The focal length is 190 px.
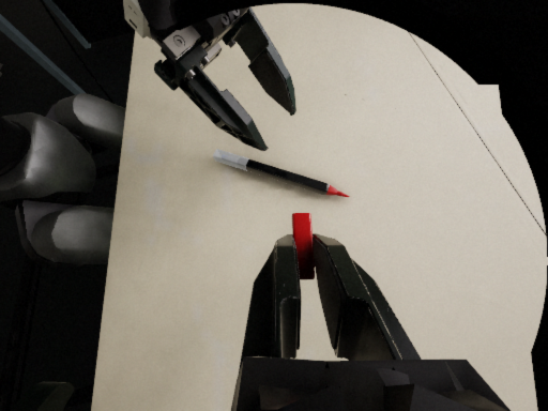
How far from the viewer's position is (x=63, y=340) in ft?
2.867

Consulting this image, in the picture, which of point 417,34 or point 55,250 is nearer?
point 417,34

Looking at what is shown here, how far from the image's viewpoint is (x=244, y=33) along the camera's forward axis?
0.148m

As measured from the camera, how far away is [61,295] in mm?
940

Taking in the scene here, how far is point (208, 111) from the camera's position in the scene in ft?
0.458

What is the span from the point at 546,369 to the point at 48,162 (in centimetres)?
44.5

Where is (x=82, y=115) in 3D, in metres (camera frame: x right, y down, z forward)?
(-0.346, -0.164, 0.351)

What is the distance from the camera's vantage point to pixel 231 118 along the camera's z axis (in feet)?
0.457

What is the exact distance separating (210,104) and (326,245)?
0.118 meters

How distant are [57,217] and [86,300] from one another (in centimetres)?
97.2

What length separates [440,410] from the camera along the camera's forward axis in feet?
0.071

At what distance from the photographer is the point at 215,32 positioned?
10.8 centimetres

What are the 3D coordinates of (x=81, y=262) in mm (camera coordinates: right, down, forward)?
(-302, 90, 304)

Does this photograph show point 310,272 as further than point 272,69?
No

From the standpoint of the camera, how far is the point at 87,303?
923mm

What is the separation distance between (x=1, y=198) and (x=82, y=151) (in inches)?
4.69

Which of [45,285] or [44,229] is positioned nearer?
[44,229]
